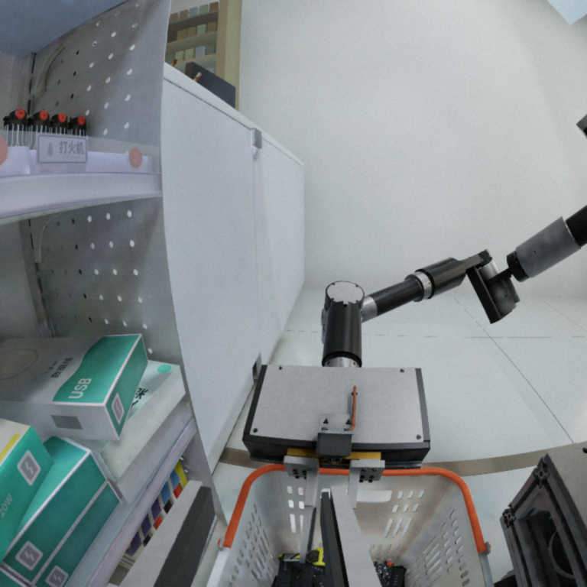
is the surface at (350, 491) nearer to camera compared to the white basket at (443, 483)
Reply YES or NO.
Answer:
YES
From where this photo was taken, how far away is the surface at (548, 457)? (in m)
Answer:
0.210 m
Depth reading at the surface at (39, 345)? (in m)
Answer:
0.204 m
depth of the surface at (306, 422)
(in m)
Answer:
0.234 m
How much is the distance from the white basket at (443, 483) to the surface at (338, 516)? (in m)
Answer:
0.447 m
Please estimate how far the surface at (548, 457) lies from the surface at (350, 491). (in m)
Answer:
0.236 m
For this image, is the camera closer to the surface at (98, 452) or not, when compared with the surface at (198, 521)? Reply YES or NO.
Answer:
NO
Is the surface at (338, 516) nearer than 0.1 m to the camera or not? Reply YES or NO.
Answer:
YES
